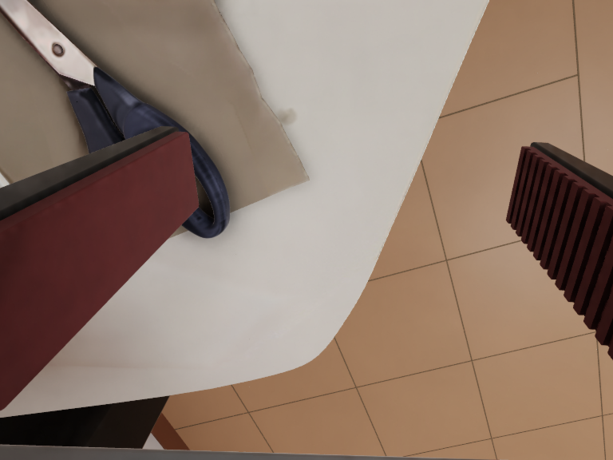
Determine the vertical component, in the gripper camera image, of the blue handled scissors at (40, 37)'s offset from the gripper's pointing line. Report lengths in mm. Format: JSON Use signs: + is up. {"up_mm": 34}
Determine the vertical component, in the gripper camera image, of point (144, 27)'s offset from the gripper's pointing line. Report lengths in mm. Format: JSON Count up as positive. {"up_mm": 38}
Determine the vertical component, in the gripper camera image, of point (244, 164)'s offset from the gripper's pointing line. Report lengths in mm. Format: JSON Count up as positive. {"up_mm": -35}
